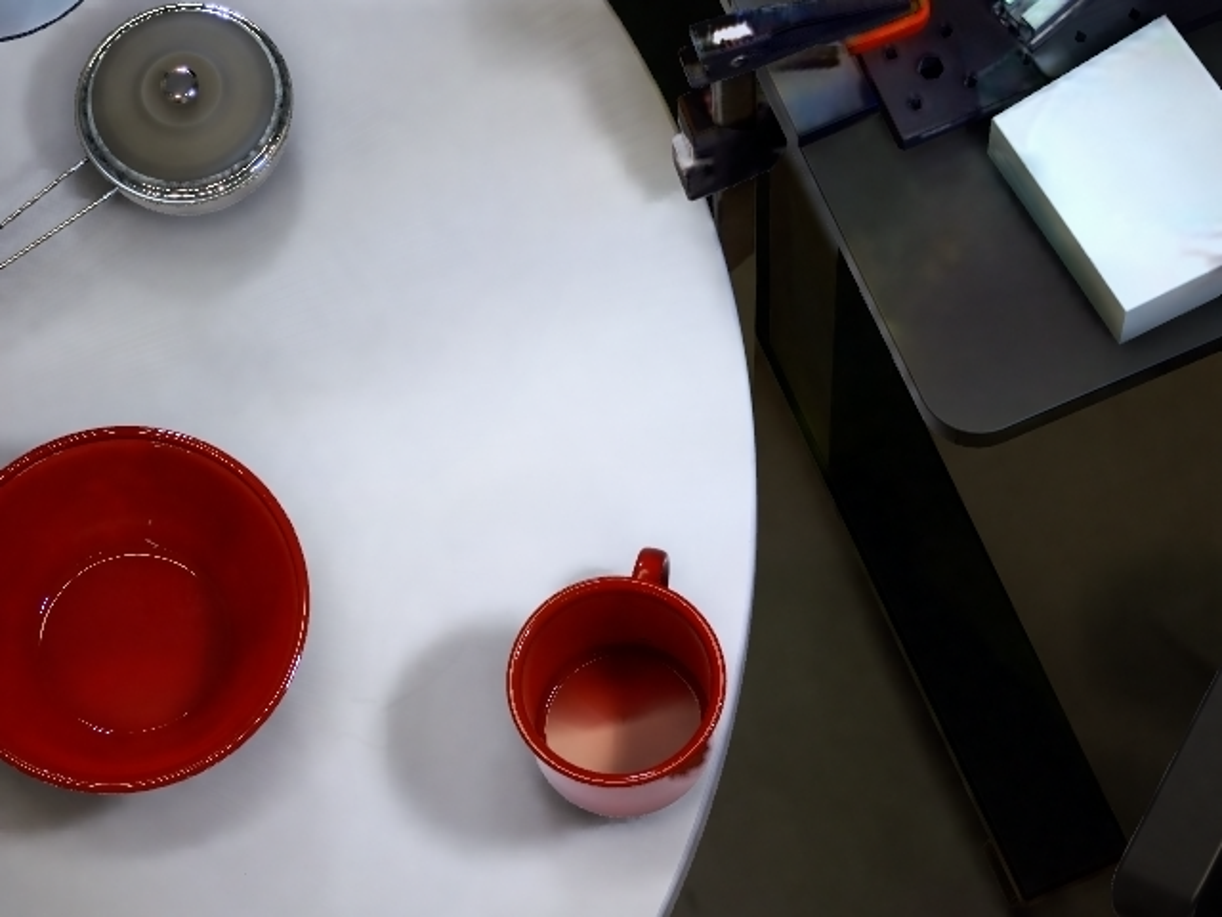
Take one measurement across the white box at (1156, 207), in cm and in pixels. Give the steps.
Actual size ≈ 11.2 cm
Edge pixels: (1073, 70), (1212, 299)
Size in the image = √((1212 - 1073)² + (299 - 70)²) = 268 px
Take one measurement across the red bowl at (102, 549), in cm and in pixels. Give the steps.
Actual size ≈ 16.0 cm
Edge pixels: (154, 427), (154, 789)
Size in the image = 789 - 427 = 362 px
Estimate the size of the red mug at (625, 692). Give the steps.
Actual size ≈ 9.0 cm
Edge pixels: (527, 743), (719, 644)
Size in the image = √((719 - 527)² + (743 - 644)²) = 216 px
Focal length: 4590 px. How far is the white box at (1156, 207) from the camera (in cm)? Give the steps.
Depth = focal length × actual size / size in the image = 4590 × 11.2 / 268 = 191.8 cm
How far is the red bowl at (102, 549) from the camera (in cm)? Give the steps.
Depth = focal length × actual size / size in the image = 4590 × 16.0 / 362 = 202.9 cm
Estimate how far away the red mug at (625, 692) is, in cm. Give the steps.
Depth = focal length × actual size / size in the image = 4590 × 9.0 / 216 = 191.2 cm
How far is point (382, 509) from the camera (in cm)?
202.6
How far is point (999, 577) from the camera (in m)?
2.705
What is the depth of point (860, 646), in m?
2.761
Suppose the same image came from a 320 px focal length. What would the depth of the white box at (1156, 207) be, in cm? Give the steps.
Depth = focal length × actual size / size in the image = 320 × 11.2 / 268 = 13.4 cm
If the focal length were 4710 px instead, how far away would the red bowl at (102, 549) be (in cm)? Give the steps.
Depth = focal length × actual size / size in the image = 4710 × 16.0 / 362 = 208.2 cm
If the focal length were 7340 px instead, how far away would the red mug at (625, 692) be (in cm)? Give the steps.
Depth = focal length × actual size / size in the image = 7340 × 9.0 / 216 = 305.8 cm
